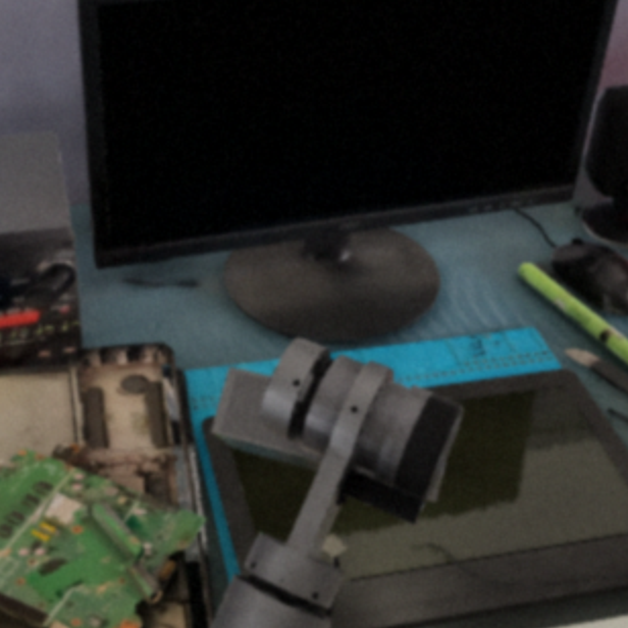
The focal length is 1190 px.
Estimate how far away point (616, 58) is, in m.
1.44
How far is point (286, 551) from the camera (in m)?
0.57
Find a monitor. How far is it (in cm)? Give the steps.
Location: (235, 160)
Edge pixels: (87, 175), (586, 131)
Span in pixels = sqrt((586 - 87)^2 + (175 - 131)^2) = 501 px
Physical span: about 50.8 cm
Depth = focal length * physical span / span in pixels = 1190 * 50.8 / 501 = 120.7 cm
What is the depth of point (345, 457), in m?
0.58
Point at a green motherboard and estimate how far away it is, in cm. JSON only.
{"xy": [9, 553], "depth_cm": 90.3}
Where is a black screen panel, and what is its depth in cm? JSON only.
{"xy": [402, 582], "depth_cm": 92.4}
